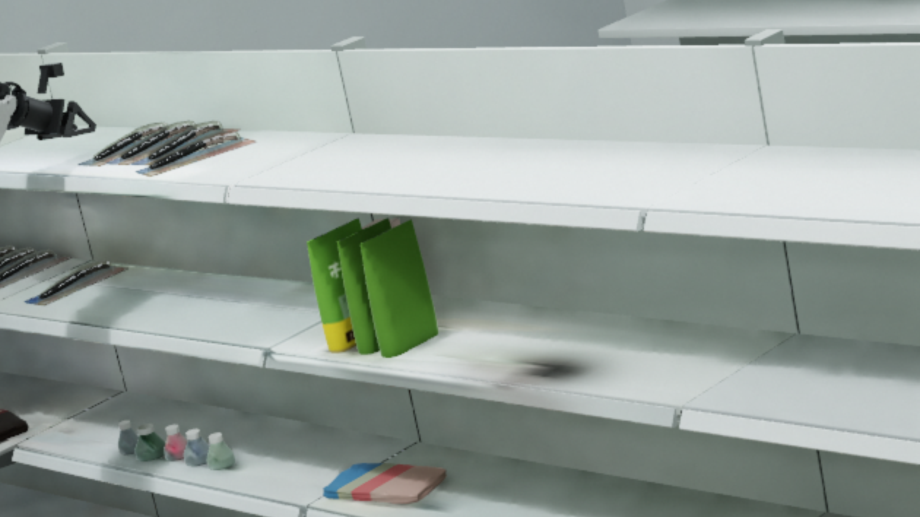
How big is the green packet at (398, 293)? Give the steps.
True span ≈ 20.1 cm
Endpoints: (384, 232), (411, 348)
Span in the image = sqrt((411 - 384)^2 + (348 - 232)^2) = 119 px
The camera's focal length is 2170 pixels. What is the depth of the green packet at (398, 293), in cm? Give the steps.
Distance = focal length * true span / span in the image = 2170 * 20.1 / 119 = 366.5 cm
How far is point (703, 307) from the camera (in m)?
3.43
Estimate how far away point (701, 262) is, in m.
3.40
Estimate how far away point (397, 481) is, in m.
3.82
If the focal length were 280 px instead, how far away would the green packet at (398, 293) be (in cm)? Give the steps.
Distance = focal length * true span / span in the image = 280 * 20.1 / 119 = 47.3 cm
